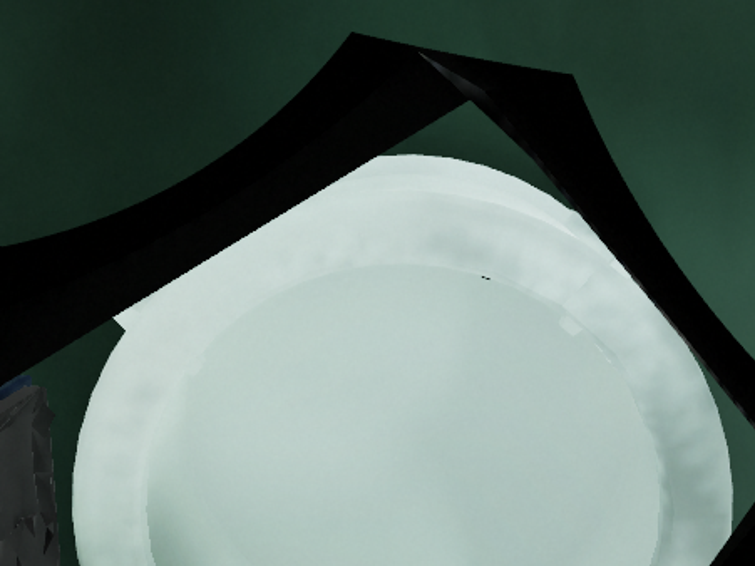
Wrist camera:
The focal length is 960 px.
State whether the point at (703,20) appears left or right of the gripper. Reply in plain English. In this image, the point at (703,20) sits on the gripper's right.
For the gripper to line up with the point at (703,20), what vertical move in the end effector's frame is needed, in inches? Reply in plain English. The TCP, moving up or down in the tool frame to center on the point at (703,20), needs to go 2.1 inches up.
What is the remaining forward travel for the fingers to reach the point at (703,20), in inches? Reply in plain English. The forward distance from the fingertips along the gripper's axis to the point at (703,20) is 1.1 inches.
